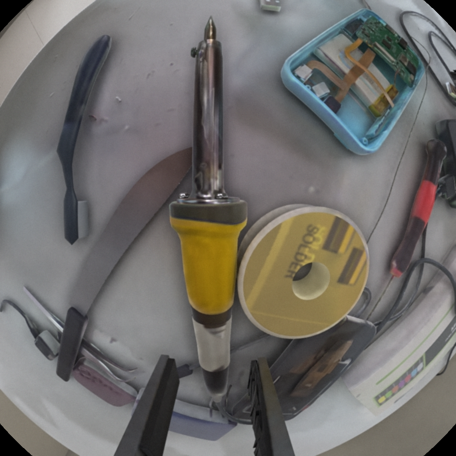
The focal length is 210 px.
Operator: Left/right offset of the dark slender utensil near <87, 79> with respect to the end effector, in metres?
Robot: left by 0.068m
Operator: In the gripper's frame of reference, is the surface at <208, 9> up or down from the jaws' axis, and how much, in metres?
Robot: up by 0.205m
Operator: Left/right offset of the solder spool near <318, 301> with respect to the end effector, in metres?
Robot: right by 0.048m
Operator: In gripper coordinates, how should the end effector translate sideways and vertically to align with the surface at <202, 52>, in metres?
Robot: left by 0.004m, up by 0.143m
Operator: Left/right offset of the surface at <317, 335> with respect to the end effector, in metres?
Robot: right by 0.056m
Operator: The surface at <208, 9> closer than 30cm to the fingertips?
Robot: yep
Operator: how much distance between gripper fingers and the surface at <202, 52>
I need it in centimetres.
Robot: 14.3cm
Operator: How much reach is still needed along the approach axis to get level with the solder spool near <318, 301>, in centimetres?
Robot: 0.8cm
